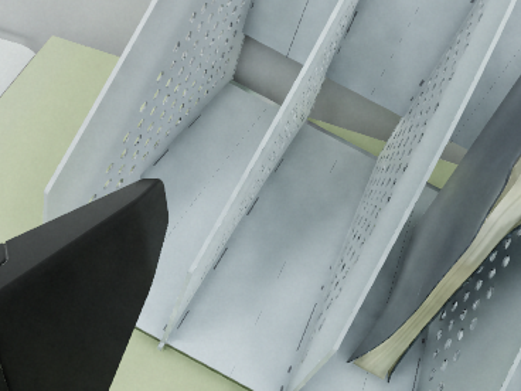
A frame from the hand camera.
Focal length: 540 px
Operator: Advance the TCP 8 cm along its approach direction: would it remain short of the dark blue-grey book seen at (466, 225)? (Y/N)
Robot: Y
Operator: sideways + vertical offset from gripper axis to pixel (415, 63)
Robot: right by 6.2 cm / down by 5.9 cm
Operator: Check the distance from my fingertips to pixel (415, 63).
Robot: 34.6 cm
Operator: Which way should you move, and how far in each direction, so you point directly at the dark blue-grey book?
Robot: right by 6.4 cm / down by 9.8 cm
